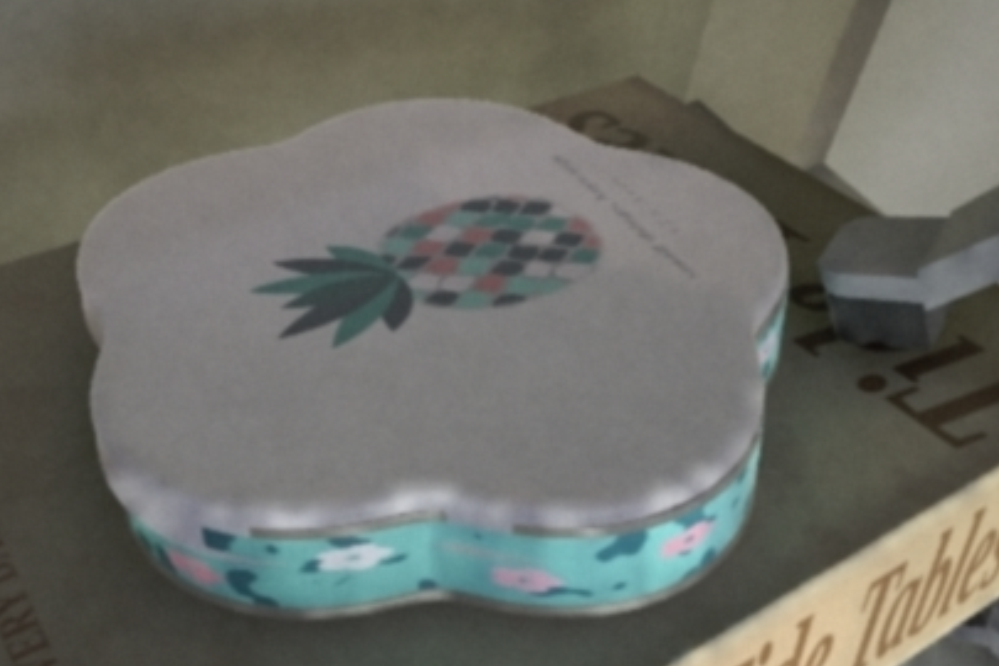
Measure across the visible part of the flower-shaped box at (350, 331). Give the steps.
Real size ≈ 10.4 cm
Opposite edges: (96, 363), (786, 277)
Size in pixels = √((786 - 96)² + (363 - 277)²) = 695 px
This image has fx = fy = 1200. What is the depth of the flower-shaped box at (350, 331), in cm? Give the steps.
Distance = focal length × real size / size in pixels = 1200 × 10.4 / 695 = 18.0 cm
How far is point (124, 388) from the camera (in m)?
0.16
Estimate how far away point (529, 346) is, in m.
0.17
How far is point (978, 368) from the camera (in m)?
0.20
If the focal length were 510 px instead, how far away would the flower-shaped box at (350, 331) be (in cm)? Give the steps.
Distance = focal length × real size / size in pixels = 510 × 10.4 / 695 = 7.6 cm
